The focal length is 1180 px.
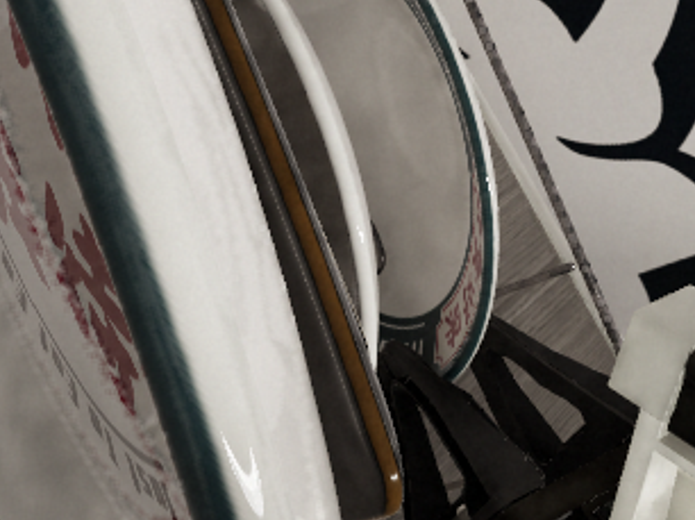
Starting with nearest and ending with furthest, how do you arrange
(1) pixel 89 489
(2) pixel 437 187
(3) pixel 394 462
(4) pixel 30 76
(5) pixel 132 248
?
(5) pixel 132 248
(4) pixel 30 76
(1) pixel 89 489
(3) pixel 394 462
(2) pixel 437 187

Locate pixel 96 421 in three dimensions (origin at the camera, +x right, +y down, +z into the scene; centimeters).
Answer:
(-3.8, 2.4, 17.7)

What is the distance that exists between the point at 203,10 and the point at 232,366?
0.689 ft

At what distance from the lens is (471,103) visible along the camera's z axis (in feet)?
1.139

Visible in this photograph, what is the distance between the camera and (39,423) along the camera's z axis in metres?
0.202

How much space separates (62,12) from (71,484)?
157 millimetres

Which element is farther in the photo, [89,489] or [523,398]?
[523,398]

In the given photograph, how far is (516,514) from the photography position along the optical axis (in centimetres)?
36.8

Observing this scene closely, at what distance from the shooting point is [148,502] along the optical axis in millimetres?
165

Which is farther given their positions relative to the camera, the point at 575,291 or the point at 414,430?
the point at 575,291

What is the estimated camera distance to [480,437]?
1.276ft

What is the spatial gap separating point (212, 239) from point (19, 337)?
15.6cm

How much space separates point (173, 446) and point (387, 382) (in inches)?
14.81

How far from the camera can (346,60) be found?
17.04 inches

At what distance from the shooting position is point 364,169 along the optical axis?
17.64 inches

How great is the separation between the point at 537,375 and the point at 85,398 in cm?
27.7

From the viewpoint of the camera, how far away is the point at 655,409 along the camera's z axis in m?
0.344

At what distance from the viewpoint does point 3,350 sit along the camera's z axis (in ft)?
0.680

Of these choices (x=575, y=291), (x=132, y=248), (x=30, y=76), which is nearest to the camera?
(x=132, y=248)

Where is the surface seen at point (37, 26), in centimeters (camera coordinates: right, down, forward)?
(-1.3, -1.0, 5.0)

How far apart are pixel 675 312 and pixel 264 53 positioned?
14.8 cm

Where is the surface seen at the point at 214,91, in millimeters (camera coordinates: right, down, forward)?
(-7, -9, 64)

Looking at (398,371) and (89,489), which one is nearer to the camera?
(89,489)
